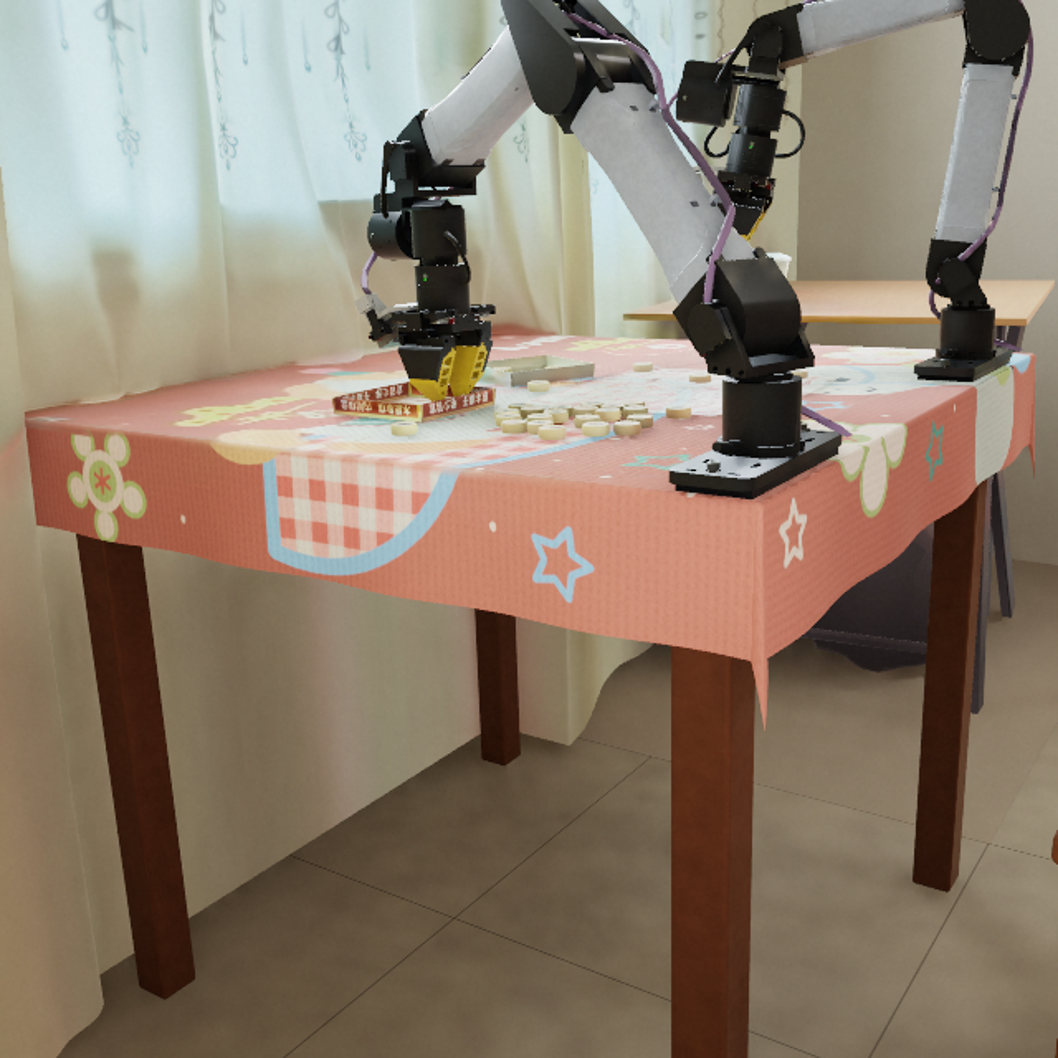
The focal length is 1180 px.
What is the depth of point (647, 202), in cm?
96.0
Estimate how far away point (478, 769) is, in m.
2.158
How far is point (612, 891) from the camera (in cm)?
176.1
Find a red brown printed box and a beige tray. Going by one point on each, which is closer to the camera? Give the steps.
Red brown printed box: at (359, 404), depth ≈ 125.7 cm
Beige tray: at (582, 369), depth ≈ 147.3 cm
Comparison: 125.7 < 147.3
Closer to the camera: red brown printed box
